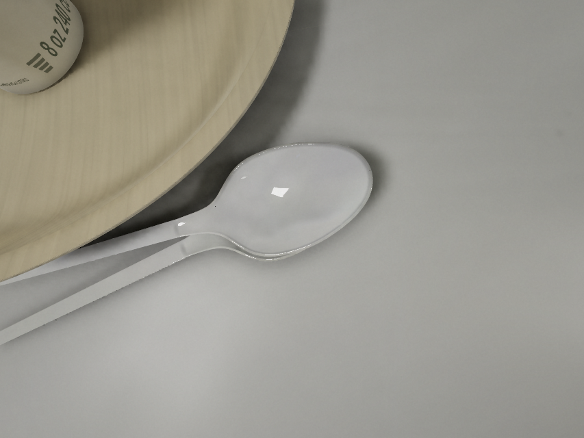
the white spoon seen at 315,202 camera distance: 7.5 cm
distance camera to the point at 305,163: 7.4 cm
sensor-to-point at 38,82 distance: 8.7 cm
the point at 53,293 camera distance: 8.4 cm
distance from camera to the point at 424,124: 8.9 cm
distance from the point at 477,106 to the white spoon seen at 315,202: 7.6 cm
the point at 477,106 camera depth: 8.9 cm
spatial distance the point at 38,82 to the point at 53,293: 9.5 cm
